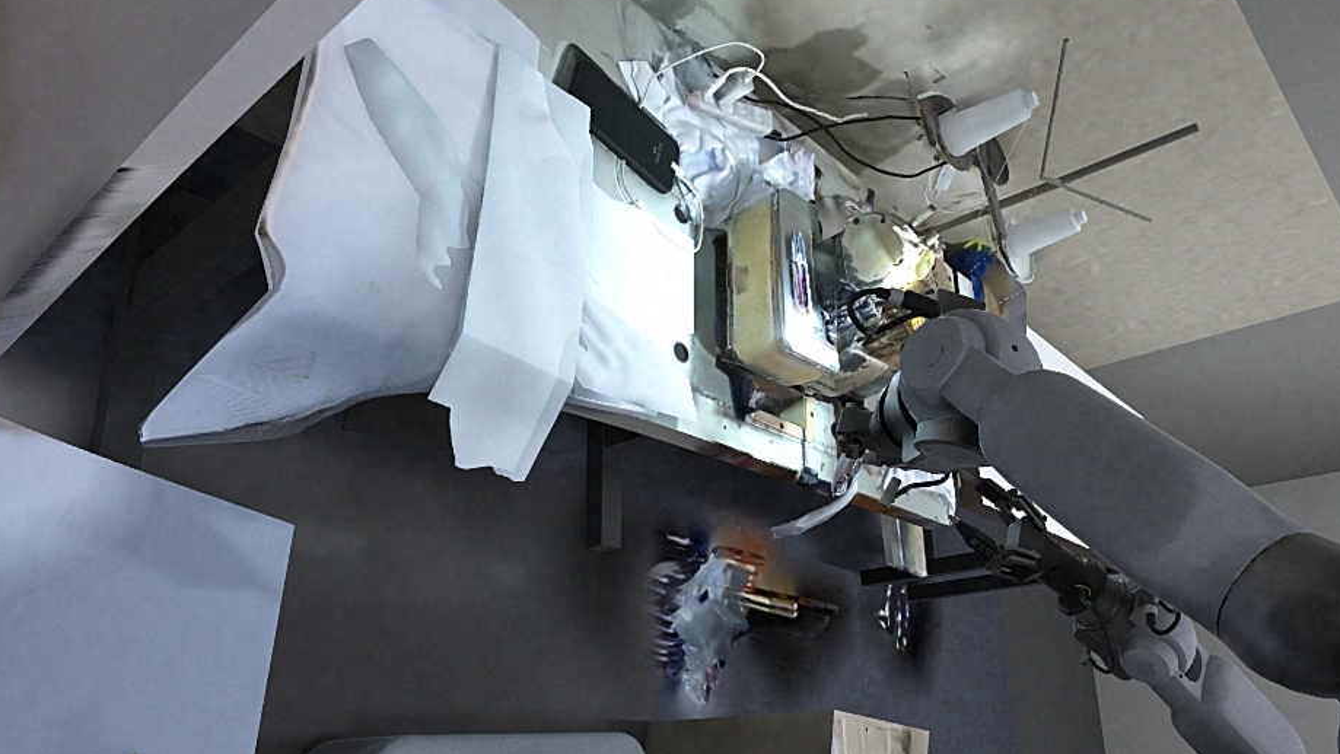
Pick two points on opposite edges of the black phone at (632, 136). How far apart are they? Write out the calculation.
Actual span ≈ 16.5 cm
Opposite edges: (570, 78), (674, 176)
Span in pixels = sqrt((674 - 570)^2 + (176 - 78)^2) = 143 px
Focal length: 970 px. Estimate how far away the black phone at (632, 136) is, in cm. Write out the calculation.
Distance from the camera = focal length * actual span / span in pixels = 970 * 16.5 / 143 = 111.9 cm
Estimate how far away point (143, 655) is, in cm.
74.4
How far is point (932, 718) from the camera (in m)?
2.636
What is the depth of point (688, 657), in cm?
198.1
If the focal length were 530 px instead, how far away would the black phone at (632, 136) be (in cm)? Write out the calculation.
Distance from the camera = focal length * actual span / span in pixels = 530 * 16.5 / 143 = 61.2 cm
